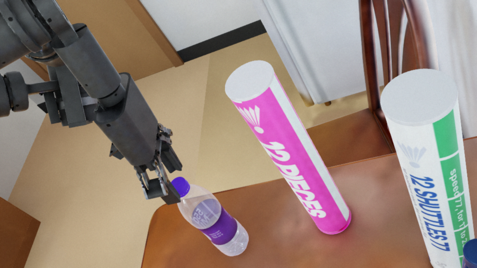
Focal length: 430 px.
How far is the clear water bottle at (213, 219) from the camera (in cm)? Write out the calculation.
Real size ≈ 5.8 cm
Edge pixels: (201, 231), (224, 209)
Size in the image = √((224 - 201)² + (231 - 209)²) = 32 px
Depth = focal length × real size / size in the image = 430 × 5.8 / 32 = 77.9 cm
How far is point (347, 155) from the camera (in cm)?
133.2
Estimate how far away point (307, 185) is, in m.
0.685
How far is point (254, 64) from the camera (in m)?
0.576
